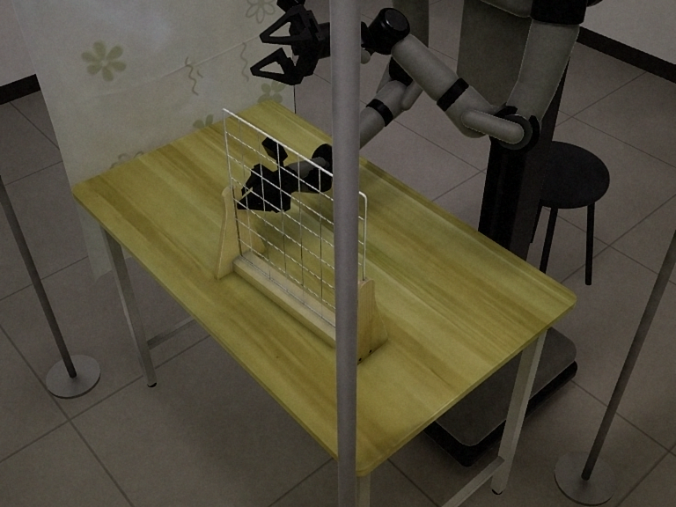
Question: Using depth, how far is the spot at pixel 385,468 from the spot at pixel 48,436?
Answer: 0.96 m

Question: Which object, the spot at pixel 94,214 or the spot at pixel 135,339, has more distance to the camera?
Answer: the spot at pixel 135,339

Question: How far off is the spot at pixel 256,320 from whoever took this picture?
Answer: 1.48 m

